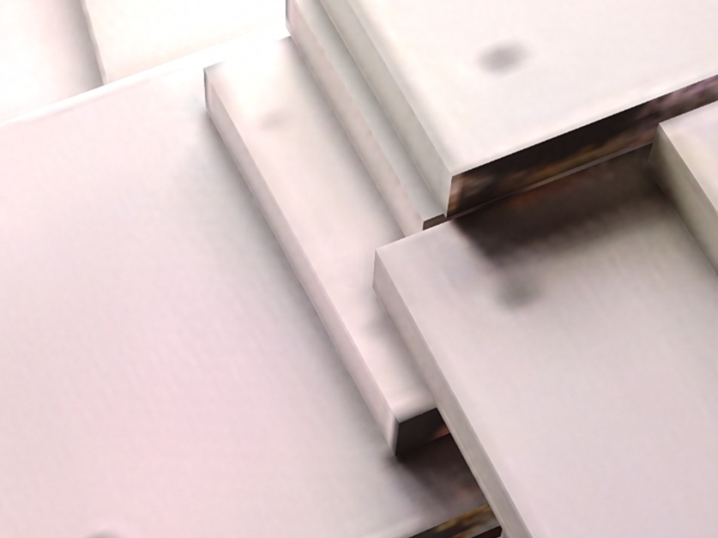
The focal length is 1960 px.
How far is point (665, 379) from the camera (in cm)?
43.6
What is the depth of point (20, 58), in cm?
57.1
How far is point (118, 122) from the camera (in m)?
0.515
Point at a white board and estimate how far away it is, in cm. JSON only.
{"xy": [303, 166], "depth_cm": 48.6}
